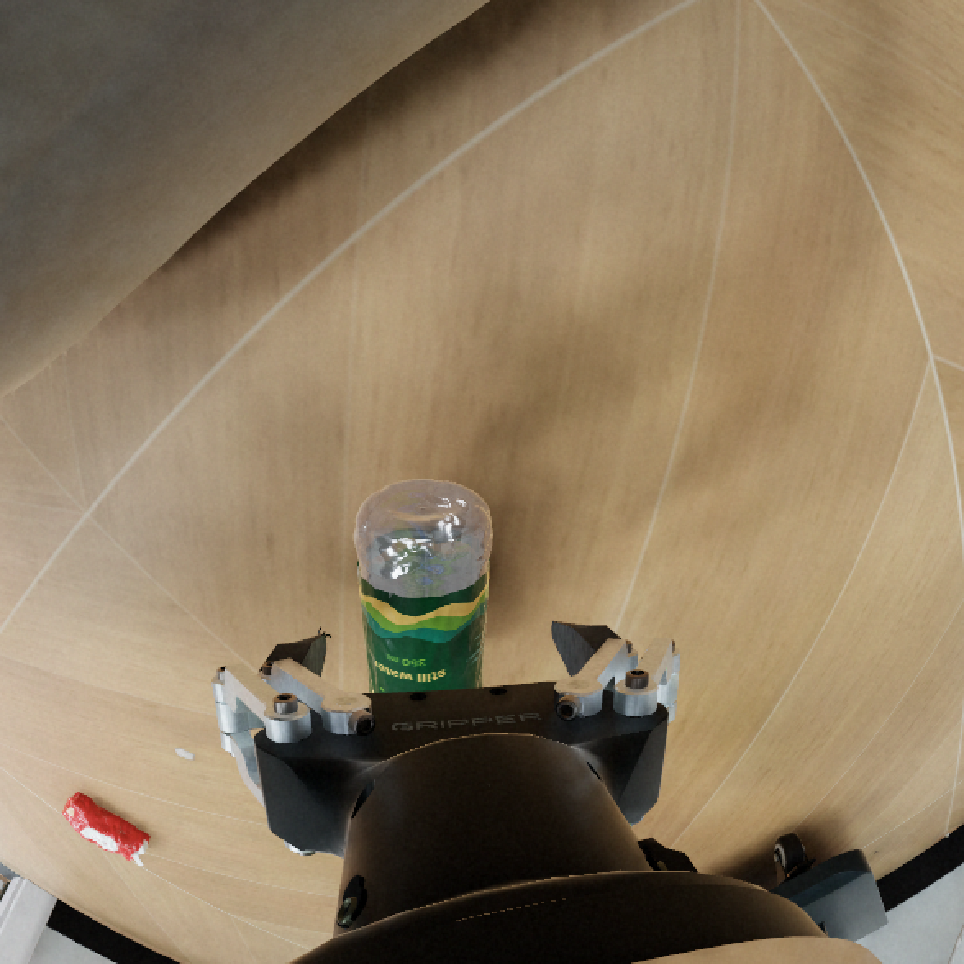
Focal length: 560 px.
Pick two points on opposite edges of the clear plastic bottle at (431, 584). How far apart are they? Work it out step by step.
True size ~ 5.1 cm
Edge pixels: (359, 588), (488, 581)
Apparent size = sqrt((488 - 359)**2 + (588 - 581)**2) = 129 px
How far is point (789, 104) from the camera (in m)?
0.154
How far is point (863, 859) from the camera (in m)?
0.286
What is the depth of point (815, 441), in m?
0.218
